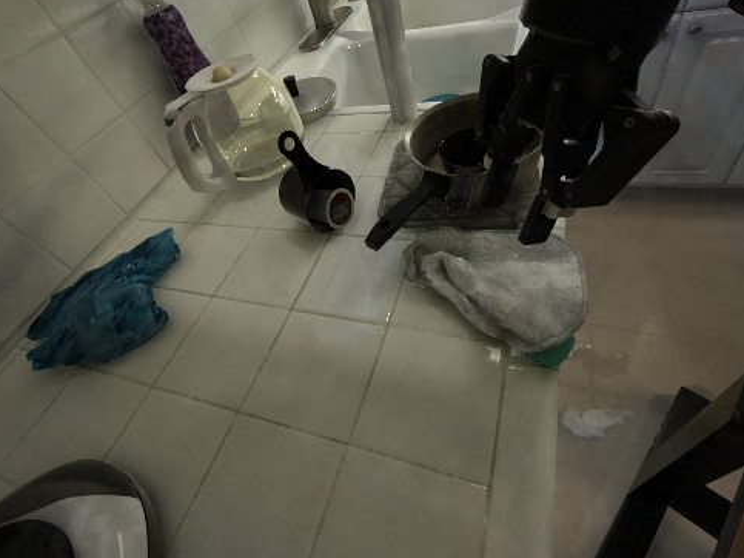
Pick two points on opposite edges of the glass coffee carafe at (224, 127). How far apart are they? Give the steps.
True span ≈ 18.0 cm
Edge pixels: (169, 149), (292, 100)
Span in pixels = √((292 − 169)² + (149 − 100)²) = 132 px
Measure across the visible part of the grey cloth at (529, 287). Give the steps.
True span ≈ 16.5 cm
Edge pixels: (428, 232), (585, 319)
Span in pixels = √((585 − 428)² + (319 − 232)²) = 179 px
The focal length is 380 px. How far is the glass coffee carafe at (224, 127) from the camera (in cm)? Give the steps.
Depth = focal length × true span / span in pixels = 380 × 18.0 / 132 = 51.8 cm
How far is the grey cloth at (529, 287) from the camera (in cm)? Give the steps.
Depth = focal length × true span / span in pixels = 380 × 16.5 / 179 = 35.0 cm
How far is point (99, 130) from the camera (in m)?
0.547
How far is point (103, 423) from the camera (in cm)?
37.1
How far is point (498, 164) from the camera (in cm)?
28.0
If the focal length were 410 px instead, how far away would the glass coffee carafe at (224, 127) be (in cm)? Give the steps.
Depth = focal length × true span / span in pixels = 410 × 18.0 / 132 = 55.9 cm
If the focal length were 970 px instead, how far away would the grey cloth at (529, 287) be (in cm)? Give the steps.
Depth = focal length × true span / span in pixels = 970 × 16.5 / 179 = 89.4 cm
